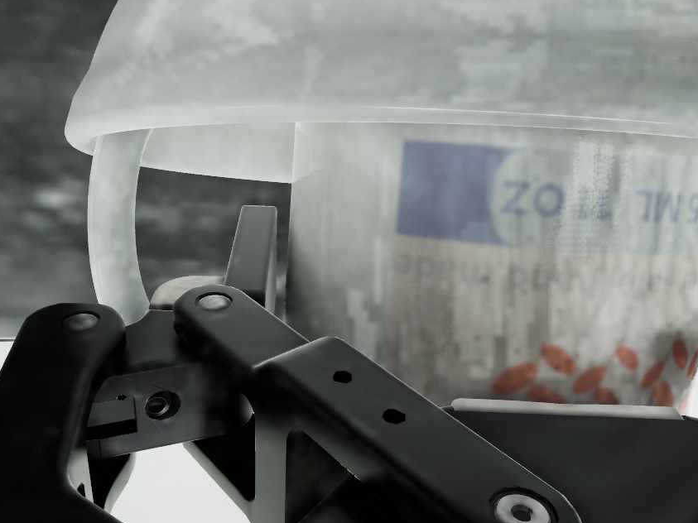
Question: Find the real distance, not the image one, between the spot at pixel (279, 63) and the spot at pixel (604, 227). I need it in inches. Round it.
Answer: roughly 2 inches

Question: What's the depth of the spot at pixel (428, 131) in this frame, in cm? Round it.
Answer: Estimated at 11 centimetres.

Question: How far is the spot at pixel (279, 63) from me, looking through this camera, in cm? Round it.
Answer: That's 9 centimetres.

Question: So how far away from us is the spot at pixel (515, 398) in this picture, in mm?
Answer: About 117 millimetres.

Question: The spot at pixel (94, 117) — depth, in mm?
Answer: I'd say 105 millimetres.

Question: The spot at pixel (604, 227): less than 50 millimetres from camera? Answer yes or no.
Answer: No

